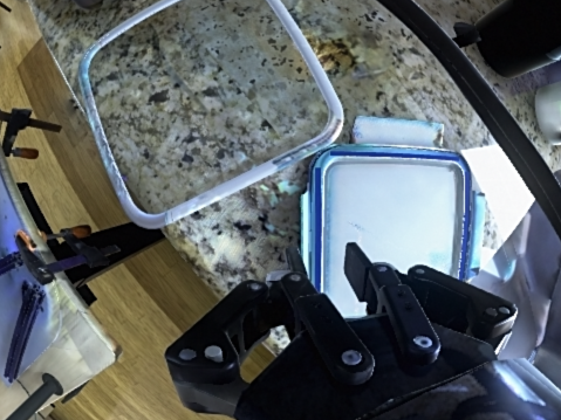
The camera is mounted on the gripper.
Query: Which is more near to the fingers, the black cycling squeeze bottle located at (507, 42) or the white bottle located at (554, 109)?
Result: black cycling squeeze bottle
Query: Looking down the gripper's axis, how far ahead of the tips is the clear glass container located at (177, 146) in centimeters?
Result: 8.4
Query: Are you pointing at the point at (368, 135) closely enough that the miss is under 5 centimetres?
Result: no
Query: What translation, sideways and vertical only, points the jaws at the clear glass container in centimeters?
Result: left 11.2, up 6.6
Query: What left/right and up/down correction puts the point at (329, 260) dead ahead of the jaws in centimeters?
Result: right 2.2, down 3.4
Query: Would a 20 centimetres advance of the TCP along its approach vector fall short of the point at (368, 135)?
Result: no
